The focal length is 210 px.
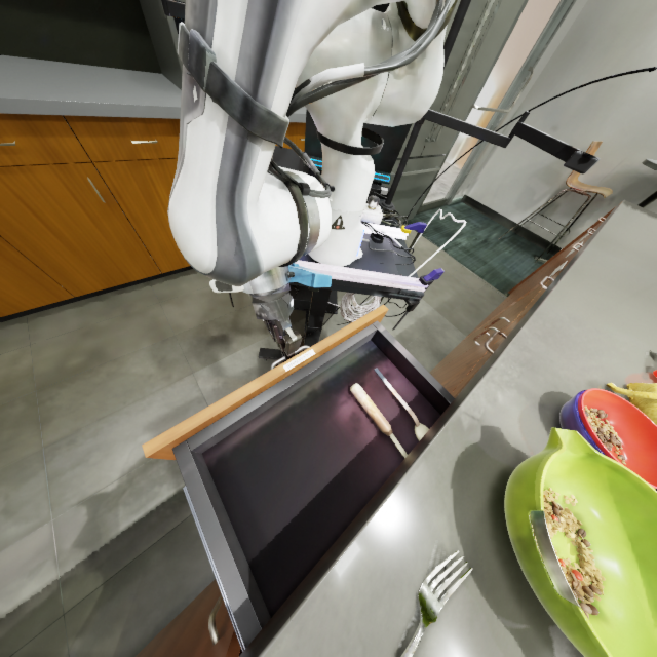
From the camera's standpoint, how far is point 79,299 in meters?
1.296

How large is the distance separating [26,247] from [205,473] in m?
1.513

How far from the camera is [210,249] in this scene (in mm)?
172

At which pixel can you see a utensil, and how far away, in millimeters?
(387, 429), 401 millimeters

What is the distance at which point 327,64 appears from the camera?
0.274 meters

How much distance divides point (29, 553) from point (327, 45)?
1.653 meters

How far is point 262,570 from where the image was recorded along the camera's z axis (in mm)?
288

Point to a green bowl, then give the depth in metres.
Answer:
(623, 504), 0.254 metres

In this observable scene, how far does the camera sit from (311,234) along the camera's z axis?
0.240 meters

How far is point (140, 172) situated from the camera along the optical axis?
1020mm

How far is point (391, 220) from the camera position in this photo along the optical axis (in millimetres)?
825

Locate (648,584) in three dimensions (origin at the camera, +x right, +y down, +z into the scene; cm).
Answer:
(35.4, 28.3, 22.8)

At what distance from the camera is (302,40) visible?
10.2 cm

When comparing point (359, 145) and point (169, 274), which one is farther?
point (169, 274)

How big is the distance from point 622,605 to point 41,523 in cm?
157.6

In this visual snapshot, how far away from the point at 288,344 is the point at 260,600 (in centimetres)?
33.7

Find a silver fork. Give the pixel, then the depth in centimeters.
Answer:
(428, 603), 21.6 centimeters

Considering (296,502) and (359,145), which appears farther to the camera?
(359,145)

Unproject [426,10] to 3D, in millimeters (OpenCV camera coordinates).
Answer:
(115, -373, 242)

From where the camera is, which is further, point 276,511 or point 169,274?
point 169,274
